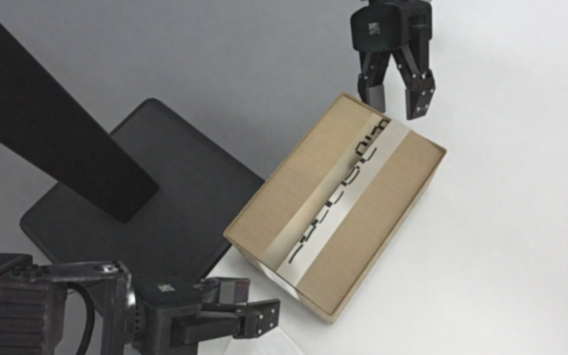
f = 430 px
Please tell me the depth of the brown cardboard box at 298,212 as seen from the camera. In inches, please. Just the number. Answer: 17.9
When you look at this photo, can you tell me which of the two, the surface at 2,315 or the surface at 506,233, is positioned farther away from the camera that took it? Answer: surface at 506,233
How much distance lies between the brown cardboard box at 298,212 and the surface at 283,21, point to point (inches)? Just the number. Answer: 57.3
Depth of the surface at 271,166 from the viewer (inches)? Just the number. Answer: 58.6
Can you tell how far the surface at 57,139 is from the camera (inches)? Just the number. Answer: 33.5
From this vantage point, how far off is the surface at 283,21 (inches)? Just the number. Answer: 68.8
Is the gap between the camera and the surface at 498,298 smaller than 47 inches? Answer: Yes.
